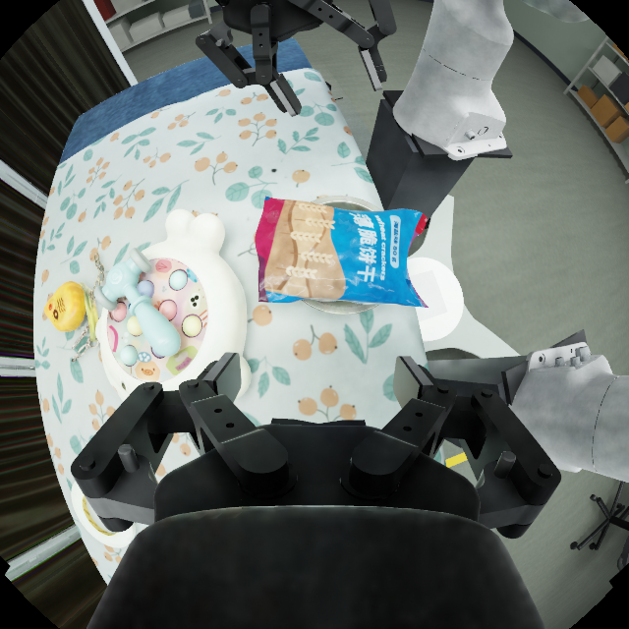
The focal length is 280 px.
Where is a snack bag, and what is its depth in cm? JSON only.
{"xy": [353, 270], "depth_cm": 24.4}
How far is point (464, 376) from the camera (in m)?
0.430
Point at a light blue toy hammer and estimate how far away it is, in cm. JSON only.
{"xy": [129, 269], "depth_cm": 25.0}
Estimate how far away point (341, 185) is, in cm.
34.4
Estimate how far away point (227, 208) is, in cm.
34.4
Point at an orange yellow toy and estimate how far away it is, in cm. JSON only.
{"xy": [63, 311], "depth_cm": 28.6}
